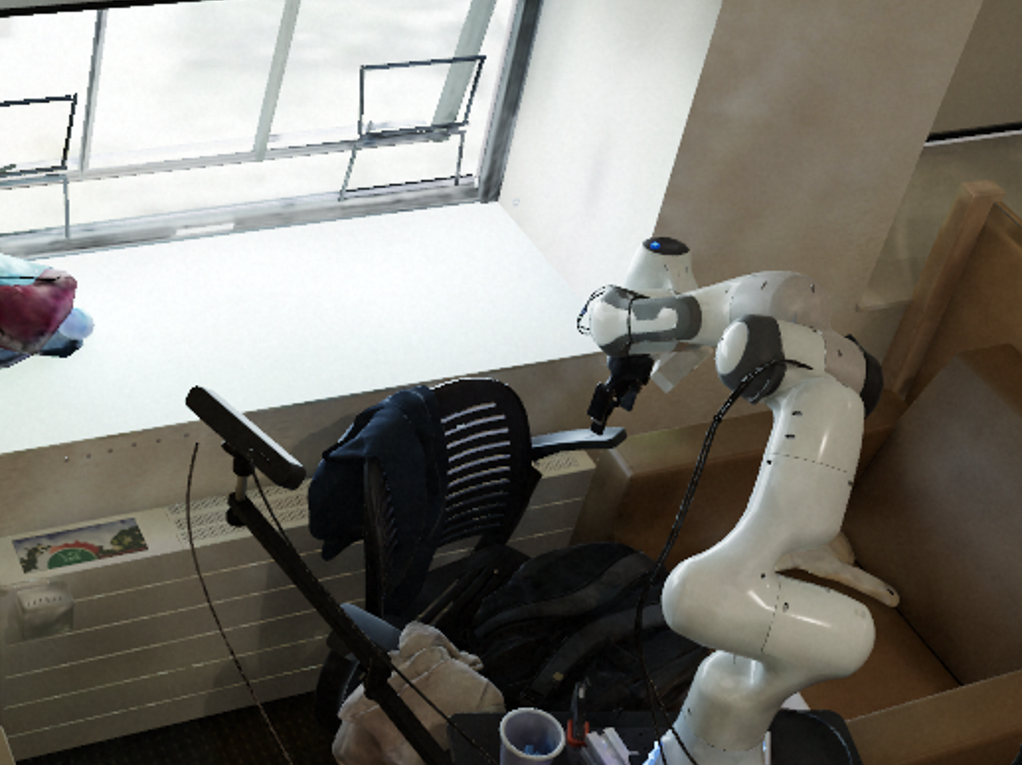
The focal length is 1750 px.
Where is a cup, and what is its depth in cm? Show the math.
Pixel: (530, 722)
Endpoints: (500, 726), (551, 761)
Apparent span = sqrt((551 - 500)^2 + (761 - 726)^2) = 62 px
Real span ≈ 8.1 cm
Depth = focal length * real span / apparent span = 1750 * 8.1 / 62 = 228.6 cm
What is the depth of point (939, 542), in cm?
307.0
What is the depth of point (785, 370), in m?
2.156
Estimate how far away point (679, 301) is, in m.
2.402
